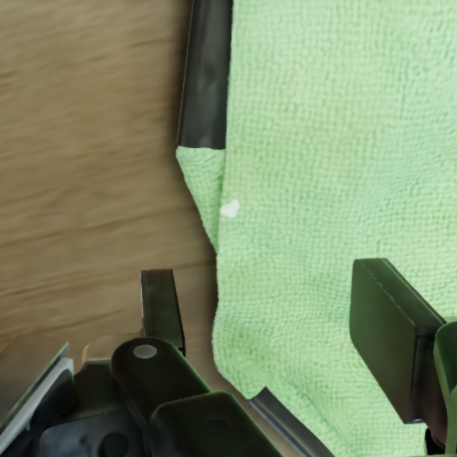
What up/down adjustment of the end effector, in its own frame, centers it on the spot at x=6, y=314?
3.2 cm down

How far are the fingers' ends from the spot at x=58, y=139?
About 8.4 cm

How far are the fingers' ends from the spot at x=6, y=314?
About 9.9 cm

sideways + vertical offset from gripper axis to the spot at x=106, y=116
3.8 cm left, then 3.3 cm up

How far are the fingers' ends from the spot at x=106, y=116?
About 7.8 cm

